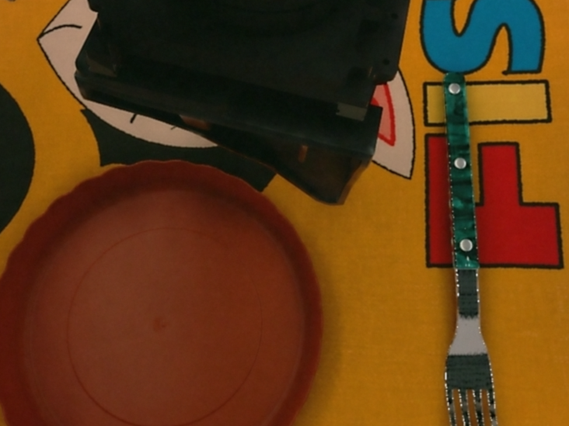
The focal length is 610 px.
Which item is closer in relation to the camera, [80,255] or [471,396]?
[471,396]

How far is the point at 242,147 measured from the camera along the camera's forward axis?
236 mm

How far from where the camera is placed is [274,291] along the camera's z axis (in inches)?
13.18

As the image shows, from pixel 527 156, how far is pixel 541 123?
0.021m

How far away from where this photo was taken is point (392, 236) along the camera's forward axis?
0.338 m

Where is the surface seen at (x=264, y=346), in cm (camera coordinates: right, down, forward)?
(-1.1, 7.2, 32.8)

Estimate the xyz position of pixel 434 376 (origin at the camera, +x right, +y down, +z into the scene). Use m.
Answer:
(0.079, 0.086, 0.319)

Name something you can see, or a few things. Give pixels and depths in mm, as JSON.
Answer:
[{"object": "fork", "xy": [465, 361], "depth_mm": 318}]

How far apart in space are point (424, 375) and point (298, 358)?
6.6 cm

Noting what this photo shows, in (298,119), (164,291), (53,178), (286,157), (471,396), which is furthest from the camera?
(53,178)

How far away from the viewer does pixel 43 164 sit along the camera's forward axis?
1.196 feet

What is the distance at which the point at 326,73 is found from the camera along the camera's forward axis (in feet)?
0.594

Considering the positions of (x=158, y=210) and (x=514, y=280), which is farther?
(x=158, y=210)

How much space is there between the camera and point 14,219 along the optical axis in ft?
1.172

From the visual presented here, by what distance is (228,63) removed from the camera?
0.183 metres

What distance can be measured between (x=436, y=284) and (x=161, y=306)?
15.1cm

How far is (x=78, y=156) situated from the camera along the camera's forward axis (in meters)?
0.364

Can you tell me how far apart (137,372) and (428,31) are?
25.9cm
